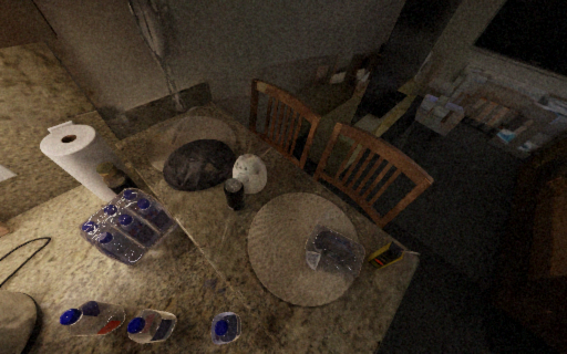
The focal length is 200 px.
Q1. distance camera the wooden chair @ (268,89)
Measure in inches.
A1. Roughly 42.8 in.

Q2. Judging by depth only, is the point at (205,207) nearer to the viewer than the blue capped bottle @ (93,314)? Write 1 for yes and 0 for no.
A2. 0

Q3. quick q: the point at (207,175) under 70 in from the cam? Write 1 for yes and 0 for no.
A3. 1

Q4. Guess how far the point at (193,169) is from the lens. Measure in inches.
A4. Estimated at 28.4 in.

